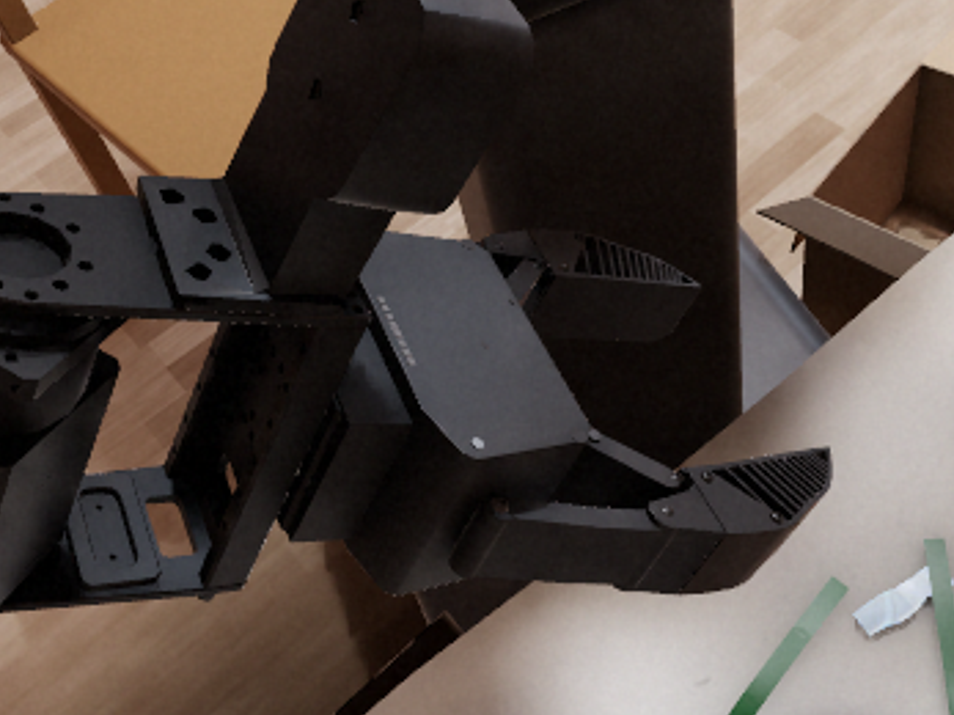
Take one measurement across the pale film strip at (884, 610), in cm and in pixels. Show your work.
Real size ≈ 3.7 cm
Edge pixels: (860, 626), (928, 584)
Size in pixels = sqrt((928 - 860)^2 + (626 - 584)^2) = 80 px
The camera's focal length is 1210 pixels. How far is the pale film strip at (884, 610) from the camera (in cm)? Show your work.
Depth = focal length * real size / size in pixels = 1210 * 3.7 / 80 = 56.0 cm
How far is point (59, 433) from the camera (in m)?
0.254
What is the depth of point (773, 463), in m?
0.347
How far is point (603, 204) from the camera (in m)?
0.780
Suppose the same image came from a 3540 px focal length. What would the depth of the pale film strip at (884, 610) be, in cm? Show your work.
Depth = focal length * real size / size in pixels = 3540 * 3.7 / 80 = 163.7 cm
